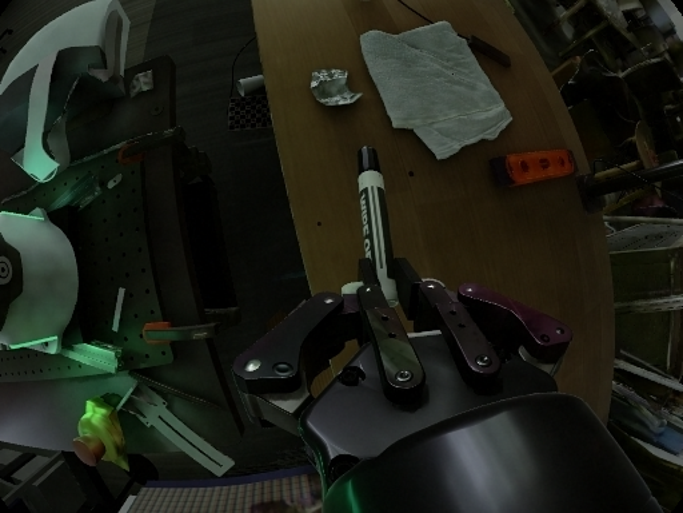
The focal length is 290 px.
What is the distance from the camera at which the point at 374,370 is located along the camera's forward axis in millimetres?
85

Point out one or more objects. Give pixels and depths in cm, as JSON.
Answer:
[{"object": "marker", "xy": [371, 221], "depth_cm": 18.0}, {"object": "orange spirit level", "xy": [539, 162], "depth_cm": 38.2}, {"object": "white towel", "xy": [436, 87], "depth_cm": 34.4}, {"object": "crumpled wrapper", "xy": [335, 90], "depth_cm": 31.8}, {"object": "white bracket", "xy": [142, 401], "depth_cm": 28.3}]

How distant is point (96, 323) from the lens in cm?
27.0

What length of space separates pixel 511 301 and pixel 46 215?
0.472m

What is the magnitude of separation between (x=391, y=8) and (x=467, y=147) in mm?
283

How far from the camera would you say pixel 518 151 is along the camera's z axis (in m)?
0.377

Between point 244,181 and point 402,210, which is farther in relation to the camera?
point 244,181

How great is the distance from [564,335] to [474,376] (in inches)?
1.98

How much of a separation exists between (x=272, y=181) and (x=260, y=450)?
1.209 meters

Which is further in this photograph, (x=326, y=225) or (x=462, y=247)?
(x=462, y=247)

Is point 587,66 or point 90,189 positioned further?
point 587,66

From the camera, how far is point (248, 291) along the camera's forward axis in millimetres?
1116

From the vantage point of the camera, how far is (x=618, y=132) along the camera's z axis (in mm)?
484

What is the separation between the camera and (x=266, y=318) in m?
1.122

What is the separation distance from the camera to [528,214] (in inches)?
14.62

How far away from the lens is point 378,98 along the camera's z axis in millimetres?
336

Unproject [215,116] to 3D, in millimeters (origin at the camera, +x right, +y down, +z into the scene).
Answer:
(-579, -640, 1127)

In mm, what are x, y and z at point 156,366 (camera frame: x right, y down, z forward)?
(-236, 141, 297)
